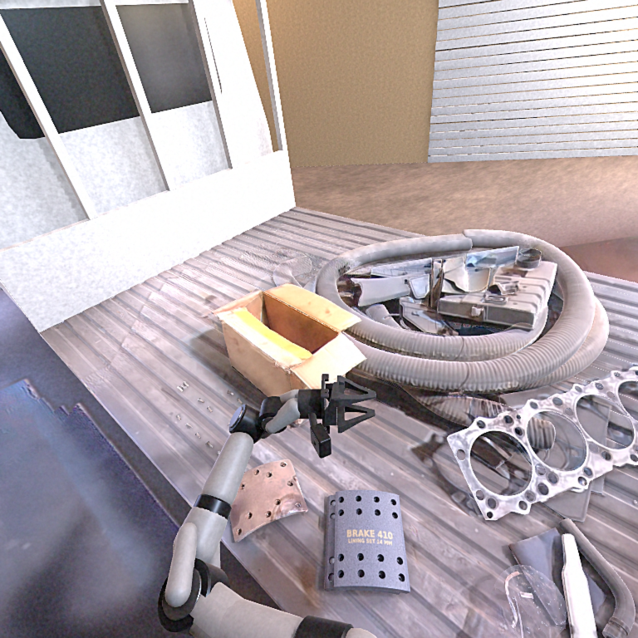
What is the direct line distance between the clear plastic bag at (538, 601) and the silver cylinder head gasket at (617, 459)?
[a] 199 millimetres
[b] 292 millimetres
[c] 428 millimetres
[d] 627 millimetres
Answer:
c
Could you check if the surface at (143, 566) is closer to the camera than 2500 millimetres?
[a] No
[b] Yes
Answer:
b
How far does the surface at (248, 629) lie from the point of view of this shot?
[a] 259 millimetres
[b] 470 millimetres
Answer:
b
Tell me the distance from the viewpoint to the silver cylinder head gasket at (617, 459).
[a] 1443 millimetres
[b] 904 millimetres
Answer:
b
